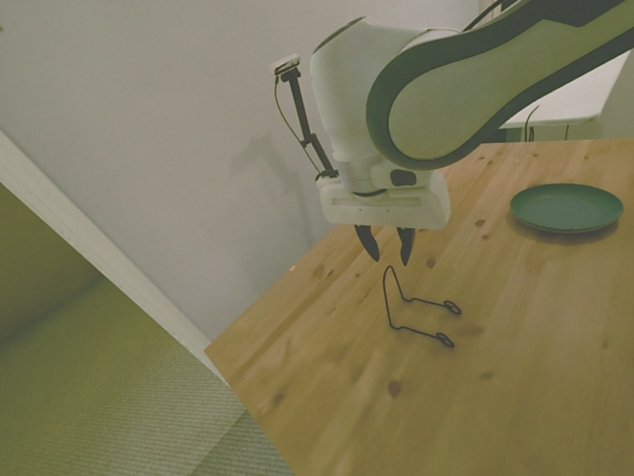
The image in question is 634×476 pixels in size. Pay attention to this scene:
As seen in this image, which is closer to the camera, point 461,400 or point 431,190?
point 431,190

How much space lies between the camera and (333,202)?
432 millimetres

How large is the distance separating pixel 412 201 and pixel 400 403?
32.8 cm

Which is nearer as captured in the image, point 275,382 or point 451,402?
point 451,402

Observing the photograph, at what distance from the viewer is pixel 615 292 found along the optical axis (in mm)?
447

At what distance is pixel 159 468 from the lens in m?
1.170

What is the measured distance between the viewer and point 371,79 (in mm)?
275

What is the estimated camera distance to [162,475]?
3.758 feet

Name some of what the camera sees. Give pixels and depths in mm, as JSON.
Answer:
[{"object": "oval plate", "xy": [537, 201], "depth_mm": 671}, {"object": "black wire rack", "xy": [449, 307], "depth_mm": 505}]

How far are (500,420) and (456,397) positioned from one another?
57mm

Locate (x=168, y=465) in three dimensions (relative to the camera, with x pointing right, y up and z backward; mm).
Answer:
(-672, -1032, -1169)

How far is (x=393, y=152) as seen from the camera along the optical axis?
224 mm

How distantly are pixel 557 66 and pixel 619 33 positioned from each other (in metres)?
0.029

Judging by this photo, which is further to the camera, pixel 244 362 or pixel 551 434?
pixel 244 362

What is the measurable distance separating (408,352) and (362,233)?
241 mm

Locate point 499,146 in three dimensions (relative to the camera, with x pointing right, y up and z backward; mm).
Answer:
(679, 340, -961)

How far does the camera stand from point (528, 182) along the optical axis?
2.458ft

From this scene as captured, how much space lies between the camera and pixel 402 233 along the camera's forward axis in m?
0.406
